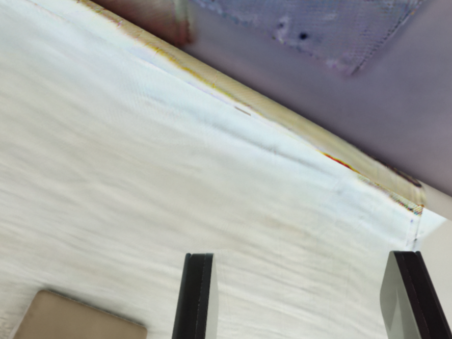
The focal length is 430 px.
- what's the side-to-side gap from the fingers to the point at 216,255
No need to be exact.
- Left: 3 centimeters.
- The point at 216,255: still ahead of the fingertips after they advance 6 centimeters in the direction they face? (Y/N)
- N.
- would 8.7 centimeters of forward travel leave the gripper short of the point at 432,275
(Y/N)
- N.
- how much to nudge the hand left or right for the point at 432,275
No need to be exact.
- Right: 6 centimeters.
